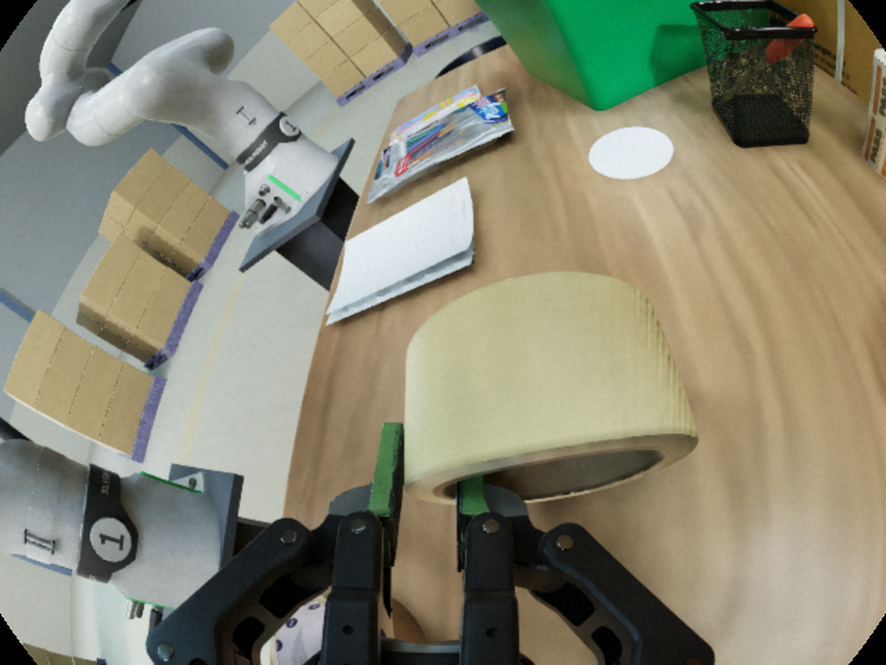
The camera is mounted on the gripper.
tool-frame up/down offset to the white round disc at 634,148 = 4.6 inches up
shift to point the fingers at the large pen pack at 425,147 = 0.6 inches to the left, then 4.2 inches up
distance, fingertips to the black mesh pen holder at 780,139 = 12.4 inches
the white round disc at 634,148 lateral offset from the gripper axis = 6.3 inches to the right
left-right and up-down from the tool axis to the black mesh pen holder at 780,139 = 10.0 inches to the right, then 5.9 inches up
